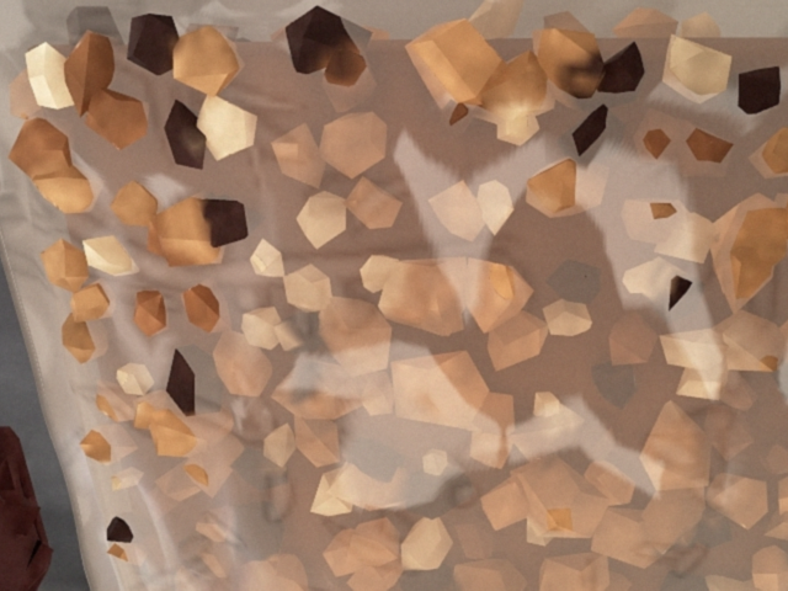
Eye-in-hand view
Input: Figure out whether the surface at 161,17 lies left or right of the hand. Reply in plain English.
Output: Compared with the jaws, the surface at 161,17 is off to the left.
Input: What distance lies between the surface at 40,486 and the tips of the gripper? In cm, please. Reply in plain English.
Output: The distance separating the surface at 40,486 from the fingertips is 6.0 centimeters.
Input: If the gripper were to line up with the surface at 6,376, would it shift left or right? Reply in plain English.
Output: To bring the tool in line with the surface at 6,376, nudge it left.
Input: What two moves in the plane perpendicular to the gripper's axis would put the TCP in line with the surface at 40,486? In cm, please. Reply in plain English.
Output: The sideways and vertical offset from the gripper's axis to the surface at 40,486 is 5.4 centimeters left and 1.7 centimeters down.
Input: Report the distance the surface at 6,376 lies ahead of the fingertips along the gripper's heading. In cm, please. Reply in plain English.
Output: In the pointing direction, the distance still to close between the jaws and the surface at 6,376 is 2.0 centimeters.
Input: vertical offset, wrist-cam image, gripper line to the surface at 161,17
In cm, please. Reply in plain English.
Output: Aligning the fingers with the surface at 161,17, as seen in the wrist camera, takes a vertical move of 4.2 centimeters up.
